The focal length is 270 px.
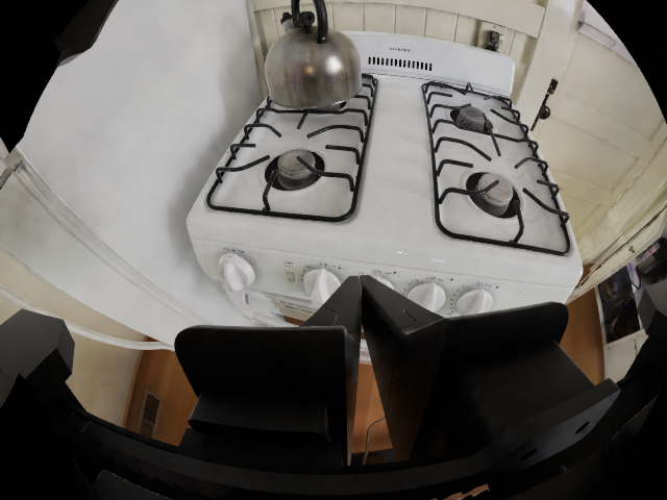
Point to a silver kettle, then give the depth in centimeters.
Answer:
(316, 59), 35.9 centimeters

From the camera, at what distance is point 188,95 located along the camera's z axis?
1.291 feet

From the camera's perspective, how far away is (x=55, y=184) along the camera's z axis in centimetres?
18.8

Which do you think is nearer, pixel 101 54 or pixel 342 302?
pixel 342 302

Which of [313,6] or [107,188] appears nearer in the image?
[107,188]

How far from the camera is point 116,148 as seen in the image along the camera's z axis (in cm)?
27.4

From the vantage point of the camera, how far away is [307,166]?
35.2 centimetres

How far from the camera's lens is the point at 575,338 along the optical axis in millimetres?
994

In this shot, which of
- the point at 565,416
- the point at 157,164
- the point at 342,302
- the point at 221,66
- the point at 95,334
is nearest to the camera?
the point at 565,416

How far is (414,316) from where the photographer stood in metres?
0.065

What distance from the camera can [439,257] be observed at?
12.10 inches

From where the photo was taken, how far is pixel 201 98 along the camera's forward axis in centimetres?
43.5

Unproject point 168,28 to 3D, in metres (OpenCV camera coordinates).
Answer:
(-0.276, -0.370, 0.276)

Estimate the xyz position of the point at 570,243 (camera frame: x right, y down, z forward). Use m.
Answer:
(0.360, -0.010, 0.294)

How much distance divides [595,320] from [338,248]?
5.778ft

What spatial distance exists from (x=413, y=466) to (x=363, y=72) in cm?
72.8

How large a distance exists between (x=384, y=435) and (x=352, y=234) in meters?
1.016

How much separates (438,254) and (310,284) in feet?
0.555

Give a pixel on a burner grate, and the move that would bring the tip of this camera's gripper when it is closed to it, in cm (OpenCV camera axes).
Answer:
[492,135], offset (26.5, -21.4, 26.7)
